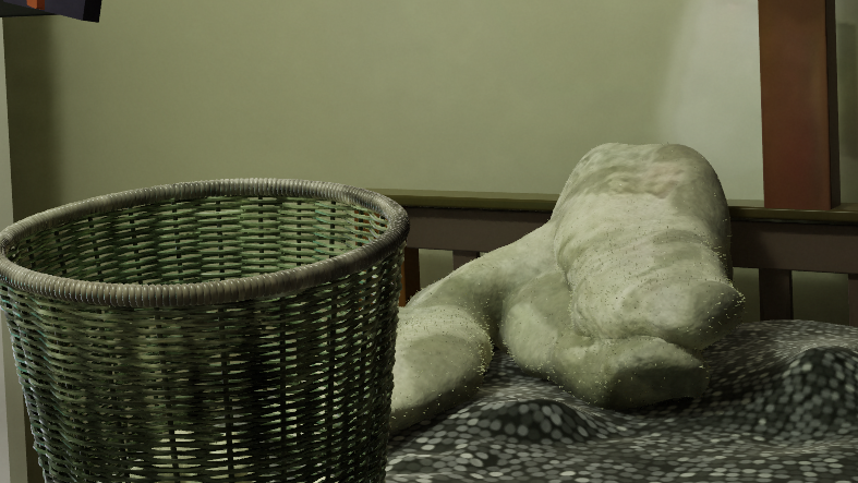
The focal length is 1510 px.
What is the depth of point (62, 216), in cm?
104.0
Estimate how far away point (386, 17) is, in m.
2.158
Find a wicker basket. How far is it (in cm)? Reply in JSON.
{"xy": [53, 449], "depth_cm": 90.4}
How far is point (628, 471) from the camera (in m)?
1.245
